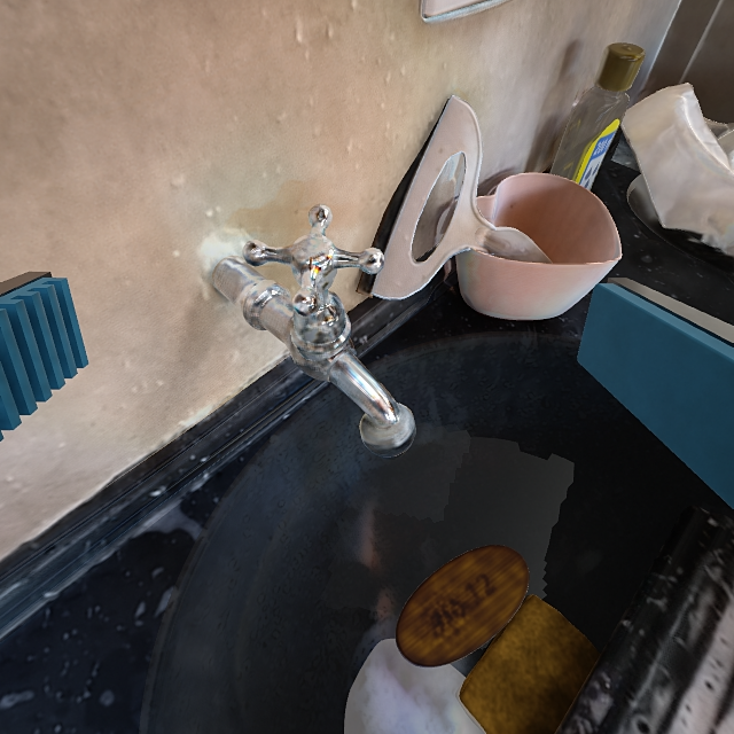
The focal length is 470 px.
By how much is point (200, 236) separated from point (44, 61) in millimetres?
87

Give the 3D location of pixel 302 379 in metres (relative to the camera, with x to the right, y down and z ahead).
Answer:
(-0.046, 0.008, 0.331)

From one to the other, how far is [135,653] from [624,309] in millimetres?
285

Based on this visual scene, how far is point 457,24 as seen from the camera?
0.886 ft

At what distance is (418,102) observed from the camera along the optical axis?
0.930ft

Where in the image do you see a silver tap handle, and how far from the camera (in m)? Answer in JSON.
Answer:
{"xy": [305, 263], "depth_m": 0.159}

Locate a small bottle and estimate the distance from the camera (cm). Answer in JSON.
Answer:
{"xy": [600, 107], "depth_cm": 37.5}

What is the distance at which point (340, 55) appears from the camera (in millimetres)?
224

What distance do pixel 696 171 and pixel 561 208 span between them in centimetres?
10.8

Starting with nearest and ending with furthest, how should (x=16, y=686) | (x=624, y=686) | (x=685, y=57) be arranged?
(x=16, y=686)
(x=624, y=686)
(x=685, y=57)

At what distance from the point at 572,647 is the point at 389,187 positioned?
39.0 centimetres

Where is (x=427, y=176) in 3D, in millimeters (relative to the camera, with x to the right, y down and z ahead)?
(40, -126, 310)

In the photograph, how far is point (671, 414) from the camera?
0.065 metres

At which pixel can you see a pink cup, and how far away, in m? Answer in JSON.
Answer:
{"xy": [583, 224], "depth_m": 0.395}

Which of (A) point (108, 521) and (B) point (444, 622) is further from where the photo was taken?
(B) point (444, 622)

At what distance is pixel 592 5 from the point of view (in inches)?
14.43

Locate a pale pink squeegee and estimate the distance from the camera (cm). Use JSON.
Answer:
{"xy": [459, 118], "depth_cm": 30.1}

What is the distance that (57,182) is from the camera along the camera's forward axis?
0.549 ft

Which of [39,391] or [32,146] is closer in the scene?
[39,391]

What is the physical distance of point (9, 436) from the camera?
20.9 cm

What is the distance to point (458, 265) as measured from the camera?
37.2 cm

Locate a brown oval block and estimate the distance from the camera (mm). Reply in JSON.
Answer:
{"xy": [449, 616], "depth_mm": 389}
